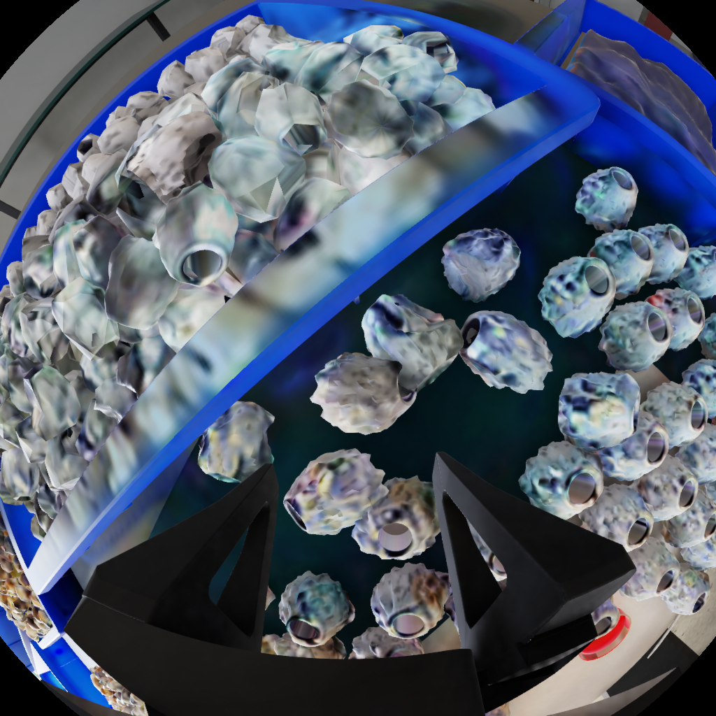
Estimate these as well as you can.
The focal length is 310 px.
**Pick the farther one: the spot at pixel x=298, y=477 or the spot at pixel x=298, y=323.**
The spot at pixel x=298, y=477.

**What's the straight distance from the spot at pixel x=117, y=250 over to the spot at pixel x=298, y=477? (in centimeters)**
13.3 cm.

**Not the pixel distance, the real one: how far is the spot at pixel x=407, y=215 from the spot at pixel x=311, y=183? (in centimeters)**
5.5 cm.

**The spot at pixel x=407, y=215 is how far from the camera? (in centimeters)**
9.3 cm.

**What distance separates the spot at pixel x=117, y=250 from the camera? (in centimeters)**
10.1 cm.

